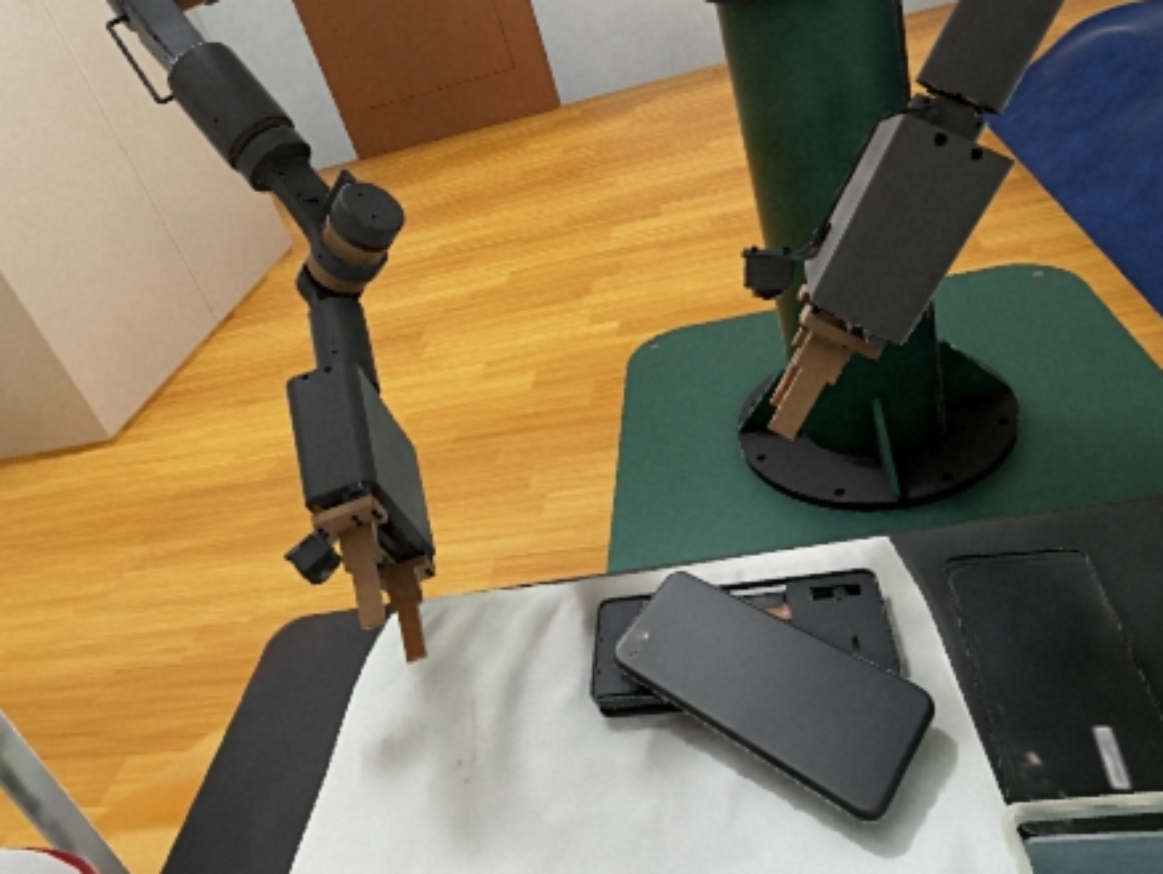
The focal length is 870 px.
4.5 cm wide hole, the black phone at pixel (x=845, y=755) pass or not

no

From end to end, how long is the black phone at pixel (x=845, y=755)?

17.1 cm

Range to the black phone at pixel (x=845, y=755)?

44.4 cm

